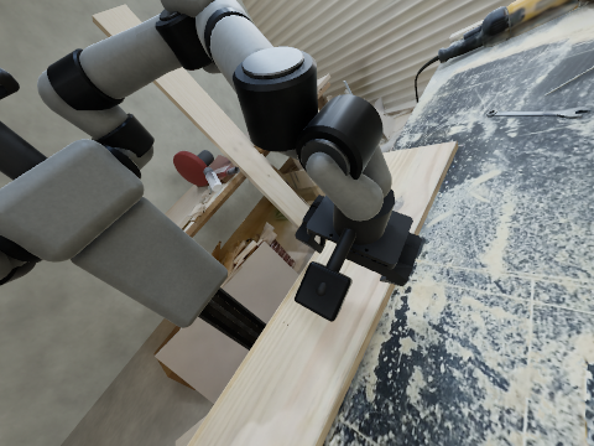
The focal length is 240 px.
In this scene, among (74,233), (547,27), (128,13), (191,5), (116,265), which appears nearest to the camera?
(191,5)

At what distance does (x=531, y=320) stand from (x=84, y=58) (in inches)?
28.03

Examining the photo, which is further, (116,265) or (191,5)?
(116,265)

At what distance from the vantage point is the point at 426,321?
0.34m

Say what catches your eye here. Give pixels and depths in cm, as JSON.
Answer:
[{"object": "silver wrench", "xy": [568, 112], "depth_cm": 45.9}]

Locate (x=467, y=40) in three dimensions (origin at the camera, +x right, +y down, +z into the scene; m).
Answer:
(0.565, -0.611, 0.826)

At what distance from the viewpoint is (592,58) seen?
1.752 ft

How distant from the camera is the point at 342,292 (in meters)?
0.21

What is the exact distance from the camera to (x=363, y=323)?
366 mm

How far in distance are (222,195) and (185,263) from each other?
39.95 inches

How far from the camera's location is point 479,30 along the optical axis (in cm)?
80.3

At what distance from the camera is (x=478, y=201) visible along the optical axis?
0.43m

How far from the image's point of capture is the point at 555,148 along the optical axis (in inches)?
16.86

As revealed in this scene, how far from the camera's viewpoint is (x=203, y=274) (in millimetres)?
573

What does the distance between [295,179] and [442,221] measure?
6.214 feet

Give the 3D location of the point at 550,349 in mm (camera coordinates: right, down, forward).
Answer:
(265, 134, 262)

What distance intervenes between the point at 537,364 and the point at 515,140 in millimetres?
422

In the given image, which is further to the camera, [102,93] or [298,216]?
[298,216]
